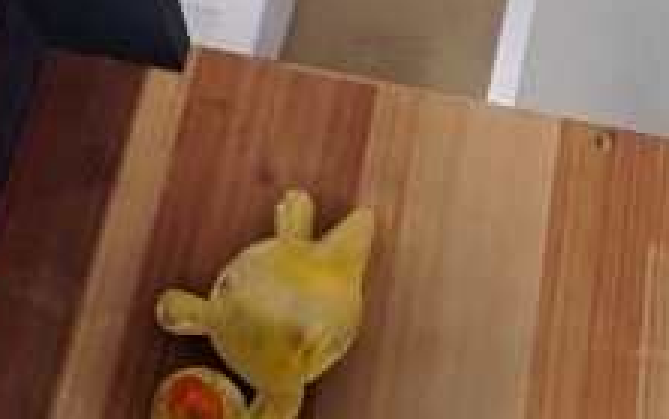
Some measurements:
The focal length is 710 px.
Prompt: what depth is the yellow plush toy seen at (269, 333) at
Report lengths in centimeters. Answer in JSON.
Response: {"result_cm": 17.9}

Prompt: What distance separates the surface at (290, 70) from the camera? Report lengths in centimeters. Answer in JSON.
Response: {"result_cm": 23.4}

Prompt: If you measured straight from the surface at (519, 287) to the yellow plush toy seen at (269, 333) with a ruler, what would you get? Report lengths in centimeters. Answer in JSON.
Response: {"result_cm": 8.6}

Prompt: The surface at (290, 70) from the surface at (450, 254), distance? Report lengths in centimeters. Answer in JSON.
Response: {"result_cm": 7.8}

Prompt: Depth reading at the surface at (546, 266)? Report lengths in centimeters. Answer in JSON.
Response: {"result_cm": 22.8}

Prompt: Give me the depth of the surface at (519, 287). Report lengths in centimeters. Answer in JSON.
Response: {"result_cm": 22.6}

